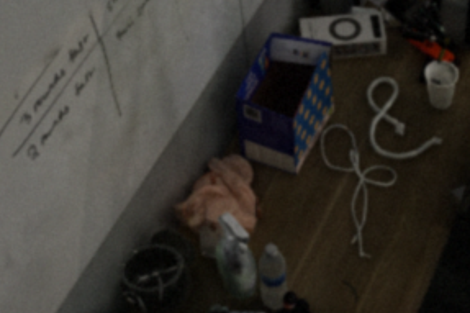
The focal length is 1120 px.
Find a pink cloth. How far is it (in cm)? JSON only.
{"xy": [208, 199], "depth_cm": 267.4}
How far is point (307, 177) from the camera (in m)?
2.83
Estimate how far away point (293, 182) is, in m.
2.82
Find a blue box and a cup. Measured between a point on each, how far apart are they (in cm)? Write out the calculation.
Blue box: at (282, 110), depth ~ 299.0 cm
Cup: at (451, 72), depth ~ 292.8 cm
Gap across the image ~ 44.9 cm
Depth gap = 299.0 - 292.8 = 6.2 cm
Straight-line distance = sqrt(gap across the image**2 + depth gap**2) = sqrt(44.9**2 + 6.2**2) = 45.3 cm
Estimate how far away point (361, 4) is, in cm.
322.0
